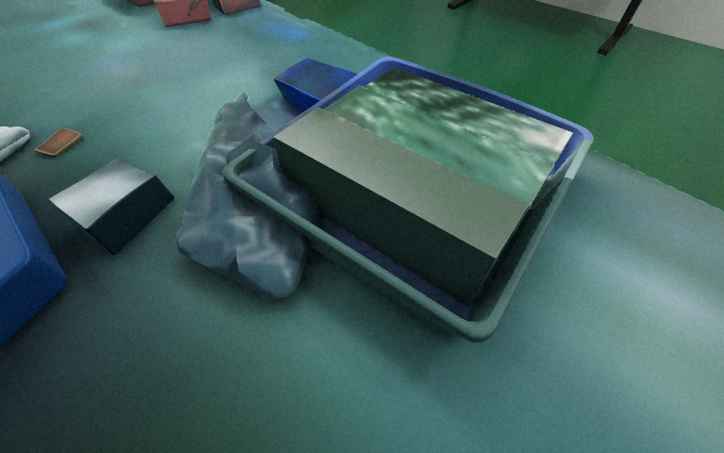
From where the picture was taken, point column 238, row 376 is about thirty-nine centimetres away.
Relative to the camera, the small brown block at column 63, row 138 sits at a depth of sixty-five centimetres.
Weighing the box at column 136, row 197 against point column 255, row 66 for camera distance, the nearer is the box at column 136, row 197.
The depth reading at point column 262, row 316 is forty-four centimetres.
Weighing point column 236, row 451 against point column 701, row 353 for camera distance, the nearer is point column 236, row 451.
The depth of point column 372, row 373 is thirty-nine centimetres.
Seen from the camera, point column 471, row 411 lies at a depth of thirty-seven centimetres.
